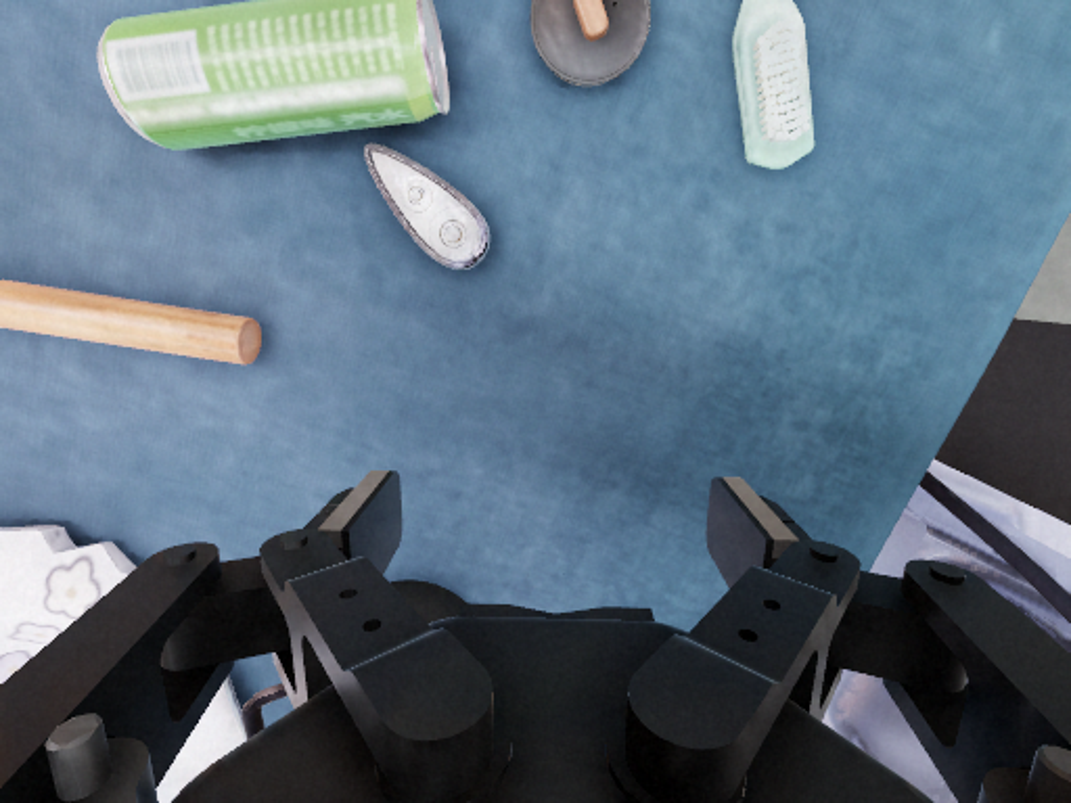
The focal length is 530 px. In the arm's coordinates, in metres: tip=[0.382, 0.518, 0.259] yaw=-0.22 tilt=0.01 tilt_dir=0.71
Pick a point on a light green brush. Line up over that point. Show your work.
Light green brush: at (758, 53)
Spot straight below the gripper: (551, 381)
Gap right in the image ≈ 0.098 m
Gap up in the image ≈ 0.170 m
Image right, in the arm's axes = (cos(yaw), sin(yaw)) = (cos(-0.22), sin(-0.22)) = (0.976, -0.218)
Image up, in the arm's axes = (-sin(yaw), cos(yaw)) = (0.218, 0.976)
Move = gap right × image right + gap up × image up = 0.098 × (0.976, -0.218) + 0.170 × (0.218, 0.976) = (0.133, 0.145) m
New position = tip + move = (0.382, 0.518) + (0.133, 0.145) = (0.515, 0.663) m
Length of the move = √(0.133² + 0.145²) = 0.197 m
Lined up before the move (within 0.02 m)? 0.197 ≥ 0.02, so no
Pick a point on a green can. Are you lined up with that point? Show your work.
Green can: at (270, 72)
Spot straight below the gripper: (551, 381)
Gap right in the image ≈ -0.125 m
Gap up in the image ≈ 0.146 m
Image right, in the arm's axes = (cos(yaw), sin(yaw)) = (cos(-0.22), sin(-0.22)) = (0.976, -0.218)
Image up, in the arm's axes = (-sin(yaw), cos(yaw)) = (0.218, 0.976)
Move = gap right × image right + gap up × image up = -0.125 × (0.976, -0.218) + 0.146 × (0.218, 0.976) = (-0.090, 0.170) m
New position = tip + move = (0.382, 0.518) + (-0.090, 0.170) = (0.292, 0.688) m
Length of the move = √((-0.090)² + 0.170²) = 0.192 m
Lined up (within 0.02 m)? 0.192 ≥ 0.02, so no
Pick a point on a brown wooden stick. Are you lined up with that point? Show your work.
Brown wooden stick: at (180, 323)
Spot straight below the gripper: (551, 381)
Gap right in the image ≈ -0.201 m
Gap up in the image ≈ 0.034 m
Image right, in the arm's axes = (cos(yaw), sin(yaw)) = (cos(-0.22), sin(-0.22)) = (0.976, -0.218)
Image up, in the arm's axes = (-sin(yaw), cos(yaw)) = (0.218, 0.976)
Move = gap right × image right + gap up × image up = -0.201 × (0.976, -0.218) + 0.034 × (0.218, 0.976) = (-0.189, 0.077) m
New position = tip + move = (0.382, 0.518) + (-0.189, 0.077) = (0.193, 0.595) m
Length of the move = √((-0.189)² + 0.077²) = 0.204 m
Lined up (within 0.02 m)? 0.204 ≥ 0.02, so no
